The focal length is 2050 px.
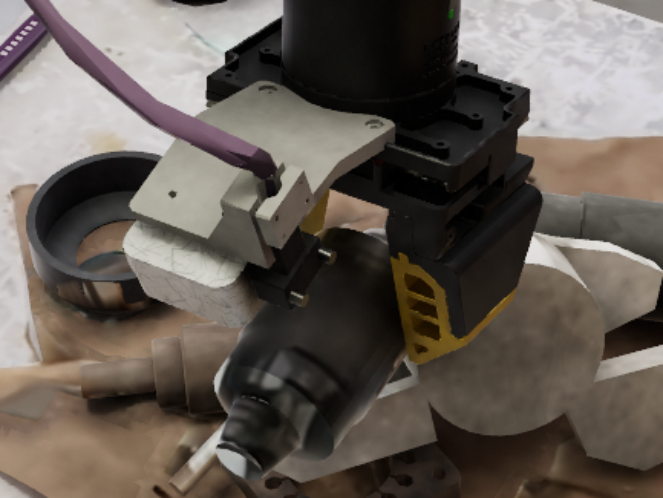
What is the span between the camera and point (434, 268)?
25.65 inches

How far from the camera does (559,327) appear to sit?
75.4 cm

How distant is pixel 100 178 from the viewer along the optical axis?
88.4 cm

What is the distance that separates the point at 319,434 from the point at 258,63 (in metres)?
0.126

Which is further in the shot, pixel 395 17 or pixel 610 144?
pixel 610 144

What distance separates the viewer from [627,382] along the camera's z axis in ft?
2.520

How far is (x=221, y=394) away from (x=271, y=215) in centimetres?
12.5

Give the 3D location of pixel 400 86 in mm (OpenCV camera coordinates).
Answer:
(22, -51, 642)

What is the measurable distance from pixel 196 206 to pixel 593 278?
221 millimetres

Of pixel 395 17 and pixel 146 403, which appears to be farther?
pixel 146 403

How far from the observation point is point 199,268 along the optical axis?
2.018 ft

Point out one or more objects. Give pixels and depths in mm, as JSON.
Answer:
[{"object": "dark grey ring", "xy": [72, 199], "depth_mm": 883}, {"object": "purple toothbrush", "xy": [2, 66], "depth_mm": 951}]

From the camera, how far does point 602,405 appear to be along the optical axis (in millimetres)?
770

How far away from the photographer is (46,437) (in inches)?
31.57

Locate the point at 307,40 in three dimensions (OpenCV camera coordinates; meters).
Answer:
(-0.008, -0.065, 0.641)

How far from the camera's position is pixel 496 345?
751 mm

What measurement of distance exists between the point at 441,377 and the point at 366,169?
0.435ft

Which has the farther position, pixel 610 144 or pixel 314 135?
pixel 610 144
